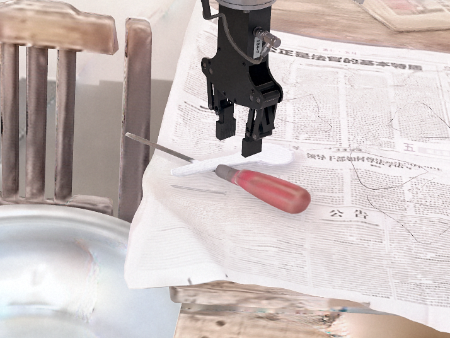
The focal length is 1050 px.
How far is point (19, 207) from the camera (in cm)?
123.3
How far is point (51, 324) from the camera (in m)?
1.213
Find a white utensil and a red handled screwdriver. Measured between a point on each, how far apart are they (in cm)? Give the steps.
White utensil: pixel (277, 153), depth ≈ 103.3 cm
Red handled screwdriver: pixel (273, 190), depth ≈ 94.5 cm
Difference in the image plane ≈ 3.1 cm
Depth difference = 103.3 − 94.5 = 8.8 cm
Total distance = √(difference in the image plane² + depth difference²) = √(3.1² + 8.8²) = 9.3 cm
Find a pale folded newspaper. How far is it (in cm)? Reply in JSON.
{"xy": [417, 17], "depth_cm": 141.2}
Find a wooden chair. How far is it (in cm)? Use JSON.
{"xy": [20, 21], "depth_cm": 119.5}
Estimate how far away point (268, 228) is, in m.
0.921
